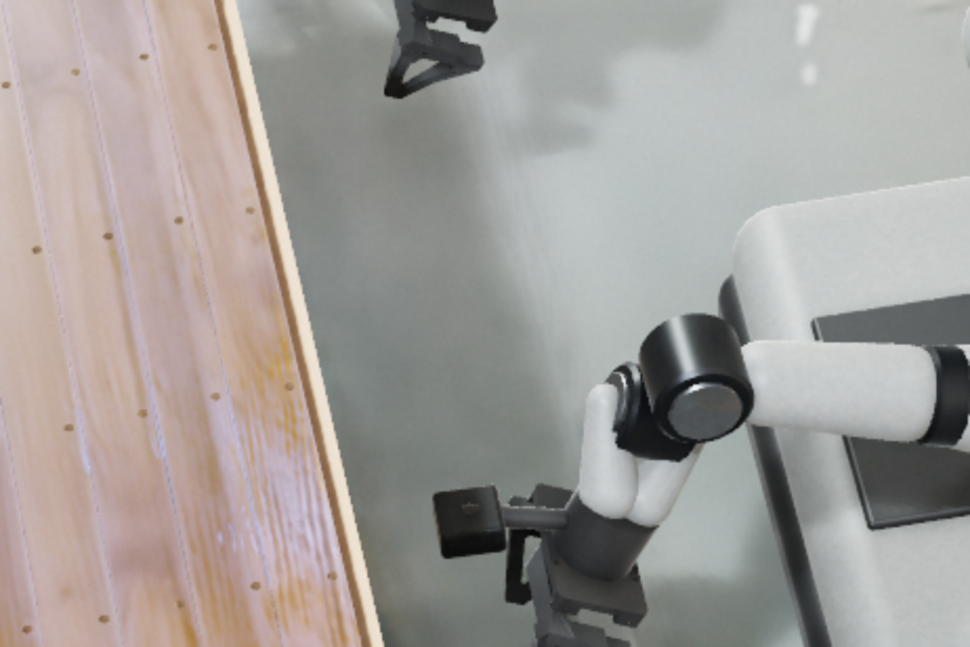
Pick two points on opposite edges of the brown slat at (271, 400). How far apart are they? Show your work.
Real size ≈ 4.0 cm
Endpoints: (231, 409), (304, 394)
Size in the image = √((304 - 231)² + (409 - 394)²) = 75 px
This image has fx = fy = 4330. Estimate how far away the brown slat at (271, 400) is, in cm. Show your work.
Distance = focal length · real size / size in the image = 4330 · 4.0 / 75 = 230.9 cm
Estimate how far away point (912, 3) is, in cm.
370.0
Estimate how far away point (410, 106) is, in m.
3.645
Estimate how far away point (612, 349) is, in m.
3.473
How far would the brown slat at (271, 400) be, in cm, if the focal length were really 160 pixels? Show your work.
Distance = focal length · real size / size in the image = 160 · 4.0 / 75 = 8.5 cm
